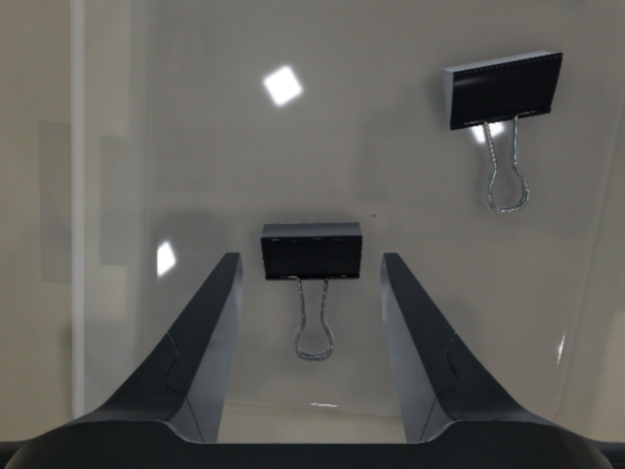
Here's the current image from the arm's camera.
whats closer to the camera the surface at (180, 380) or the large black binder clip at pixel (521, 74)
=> Looks like the surface at (180, 380).
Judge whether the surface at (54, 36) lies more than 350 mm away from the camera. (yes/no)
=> No
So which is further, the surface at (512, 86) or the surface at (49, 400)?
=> The surface at (49, 400) is further.
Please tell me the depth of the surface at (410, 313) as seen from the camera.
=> 120 mm or so.
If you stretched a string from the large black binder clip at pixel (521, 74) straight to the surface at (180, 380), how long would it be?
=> Close to 126 mm.
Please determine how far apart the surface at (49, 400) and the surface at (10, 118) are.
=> The distance is about 102 mm.
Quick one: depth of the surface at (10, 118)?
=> 162 mm, roughly.
